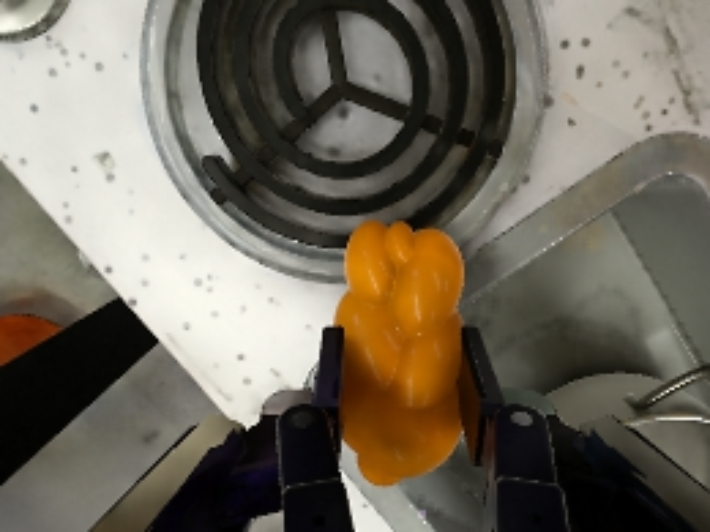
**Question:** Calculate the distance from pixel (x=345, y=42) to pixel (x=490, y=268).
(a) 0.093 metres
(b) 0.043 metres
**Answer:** a

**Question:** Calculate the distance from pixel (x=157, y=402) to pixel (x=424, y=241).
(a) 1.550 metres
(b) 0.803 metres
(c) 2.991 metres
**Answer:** b

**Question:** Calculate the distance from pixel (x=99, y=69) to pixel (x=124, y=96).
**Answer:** 0.011 metres.

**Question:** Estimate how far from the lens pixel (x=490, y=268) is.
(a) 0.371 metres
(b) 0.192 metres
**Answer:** b

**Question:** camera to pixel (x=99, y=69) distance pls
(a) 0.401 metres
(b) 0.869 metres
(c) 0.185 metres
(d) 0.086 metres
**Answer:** c

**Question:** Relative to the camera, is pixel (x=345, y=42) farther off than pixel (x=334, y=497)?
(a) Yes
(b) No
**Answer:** a

